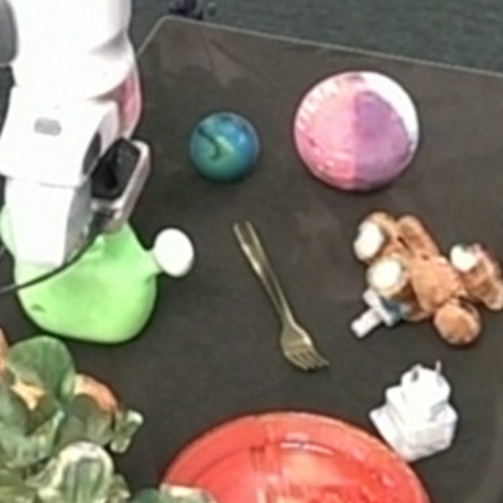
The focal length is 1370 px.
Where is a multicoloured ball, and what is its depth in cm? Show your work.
Location: (350, 128)
Endpoints: (295, 131), (417, 131)
Size in the image = 417 − 295 = 122 px
Real size ≈ 10.9 cm
Depth = focal length × real size ÷ size in the image = 1370 × 10.9 ÷ 122 = 122.4 cm
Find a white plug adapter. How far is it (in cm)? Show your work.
Location: (426, 393)
Endpoints: (402, 384), (432, 453)
Size in the image = √((432 − 402)² + (453 − 384)²) = 75 px
Real size ≈ 5.6 cm
Depth = focal length × real size ÷ size in the image = 1370 × 5.6 ÷ 75 = 102.3 cm
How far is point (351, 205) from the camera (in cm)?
126.0
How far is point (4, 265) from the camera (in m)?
1.225
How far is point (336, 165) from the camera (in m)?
1.225
